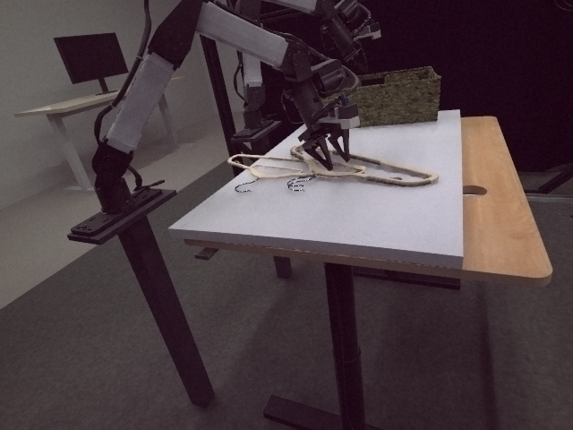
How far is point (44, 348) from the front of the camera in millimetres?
1377

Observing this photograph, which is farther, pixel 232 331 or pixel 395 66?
pixel 395 66

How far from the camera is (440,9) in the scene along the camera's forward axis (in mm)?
1781

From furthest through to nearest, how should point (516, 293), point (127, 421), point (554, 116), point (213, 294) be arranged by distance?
point (554, 116) → point (213, 294) → point (516, 293) → point (127, 421)

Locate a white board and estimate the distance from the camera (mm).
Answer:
(374, 227), 544 mm

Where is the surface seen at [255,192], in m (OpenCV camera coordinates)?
(-0.067, -0.050, 0.745)

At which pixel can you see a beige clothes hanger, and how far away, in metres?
[234, 163], 0.932 metres

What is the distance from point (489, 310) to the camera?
1177 millimetres

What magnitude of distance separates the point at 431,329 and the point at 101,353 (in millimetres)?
1206

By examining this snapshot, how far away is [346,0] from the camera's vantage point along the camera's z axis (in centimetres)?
113.0

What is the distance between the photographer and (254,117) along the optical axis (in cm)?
118.6

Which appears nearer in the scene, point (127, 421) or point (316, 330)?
point (127, 421)

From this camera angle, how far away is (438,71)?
74.88 inches

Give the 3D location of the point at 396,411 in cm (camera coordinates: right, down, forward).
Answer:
(29.7, 53.2, 92.8)

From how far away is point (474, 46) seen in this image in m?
1.76

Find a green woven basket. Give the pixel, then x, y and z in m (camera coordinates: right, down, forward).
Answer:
[401, 106], at (0.337, -0.319, 1.004)

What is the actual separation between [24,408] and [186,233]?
1.04m

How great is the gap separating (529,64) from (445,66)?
1.267 feet

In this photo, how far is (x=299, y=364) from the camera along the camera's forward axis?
1.11 meters

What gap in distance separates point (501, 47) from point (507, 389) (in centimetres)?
161.9
